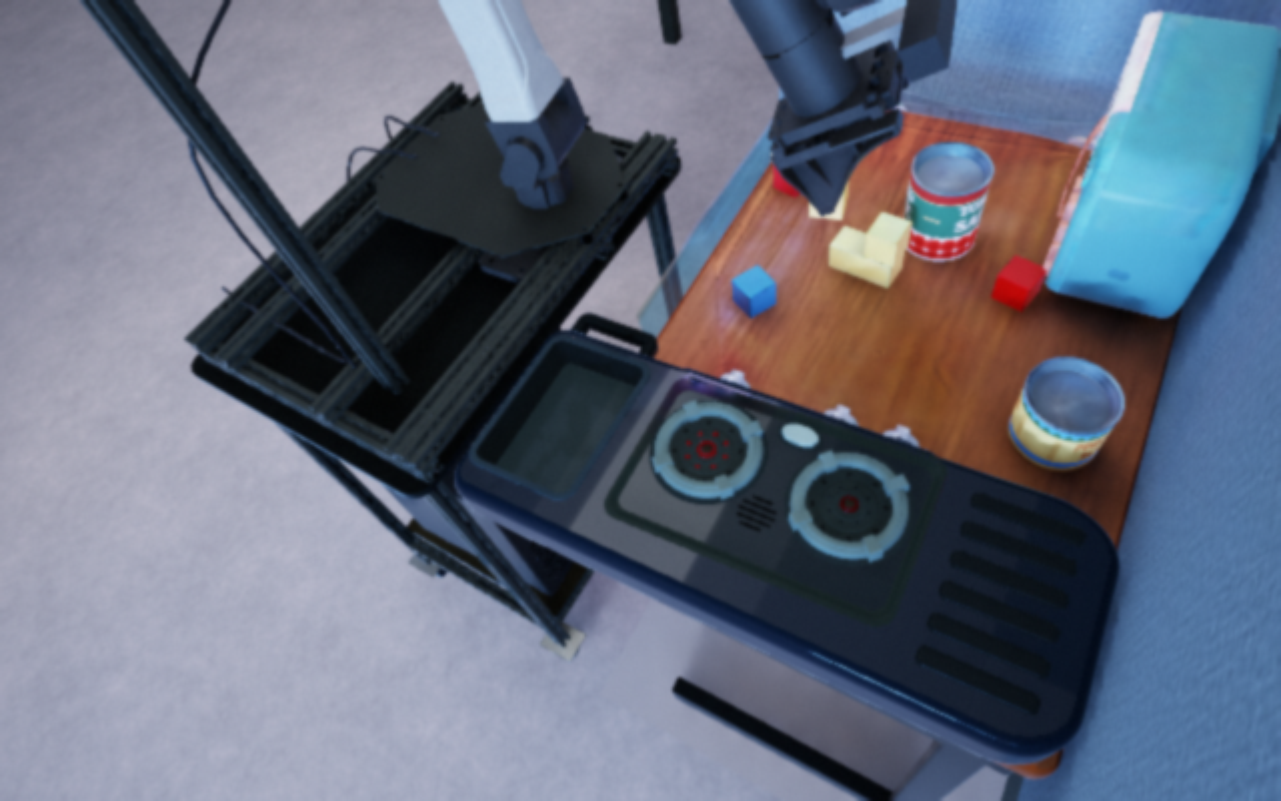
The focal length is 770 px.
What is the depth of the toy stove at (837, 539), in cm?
56.2
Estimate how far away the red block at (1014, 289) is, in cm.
63.4
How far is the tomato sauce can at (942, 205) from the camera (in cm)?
65.6
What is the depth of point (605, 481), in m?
0.591
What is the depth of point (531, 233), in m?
0.781
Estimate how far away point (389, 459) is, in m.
0.718
